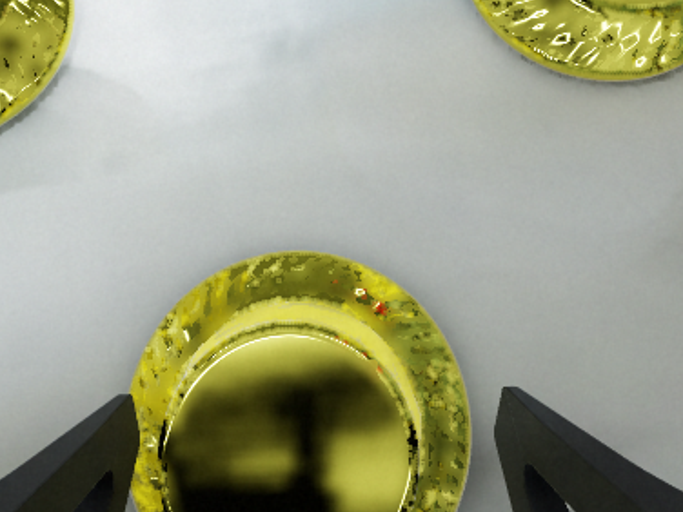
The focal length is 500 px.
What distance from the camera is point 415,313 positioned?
160 millimetres

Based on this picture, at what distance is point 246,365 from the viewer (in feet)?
0.322

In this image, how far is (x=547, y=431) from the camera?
90mm

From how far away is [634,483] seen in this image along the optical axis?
0.074m

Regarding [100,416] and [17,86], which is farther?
[17,86]

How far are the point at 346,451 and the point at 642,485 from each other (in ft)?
0.152

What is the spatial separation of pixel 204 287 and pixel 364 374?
77 mm

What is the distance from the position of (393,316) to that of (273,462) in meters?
0.068

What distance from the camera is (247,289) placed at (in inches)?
6.02

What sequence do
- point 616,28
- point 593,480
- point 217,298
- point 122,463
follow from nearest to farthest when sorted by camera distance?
point 593,480, point 122,463, point 217,298, point 616,28

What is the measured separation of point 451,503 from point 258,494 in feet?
0.253

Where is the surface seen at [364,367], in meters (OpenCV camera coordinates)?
(0.004, 0.021, 0.100)

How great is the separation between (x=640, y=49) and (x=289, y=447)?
0.180 m

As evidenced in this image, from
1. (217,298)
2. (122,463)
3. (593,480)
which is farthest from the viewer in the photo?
(217,298)

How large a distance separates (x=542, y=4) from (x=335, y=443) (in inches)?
6.56

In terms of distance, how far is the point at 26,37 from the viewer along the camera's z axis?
16.7cm

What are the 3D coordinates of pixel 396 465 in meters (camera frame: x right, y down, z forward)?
(0.010, 0.038, 0.096)

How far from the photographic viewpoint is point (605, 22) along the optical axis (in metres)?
0.177

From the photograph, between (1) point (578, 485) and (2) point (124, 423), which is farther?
(2) point (124, 423)

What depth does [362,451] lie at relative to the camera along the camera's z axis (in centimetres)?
9.7

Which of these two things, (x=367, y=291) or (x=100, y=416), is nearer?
(x=100, y=416)

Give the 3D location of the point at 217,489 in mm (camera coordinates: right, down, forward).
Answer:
(-23, 42, 94)

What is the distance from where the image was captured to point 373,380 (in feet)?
0.326
